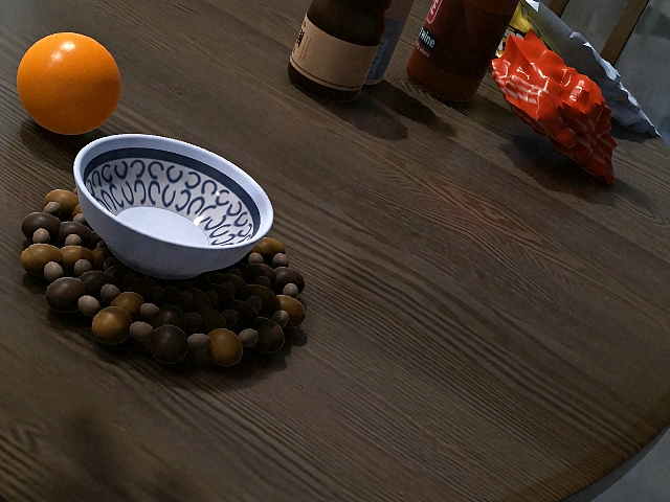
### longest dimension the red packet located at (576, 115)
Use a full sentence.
At full length, the red packet located at (576, 115) measures close to 119 mm.

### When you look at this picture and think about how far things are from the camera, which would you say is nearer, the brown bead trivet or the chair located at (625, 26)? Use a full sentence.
Between the brown bead trivet and the chair located at (625, 26), the one closer to the camera is the brown bead trivet.

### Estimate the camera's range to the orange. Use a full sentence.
The camera sees the orange at a depth of 551 mm.

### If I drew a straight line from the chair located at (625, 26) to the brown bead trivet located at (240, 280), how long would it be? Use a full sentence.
The distance from the chair located at (625, 26) to the brown bead trivet located at (240, 280) is 1275 mm.

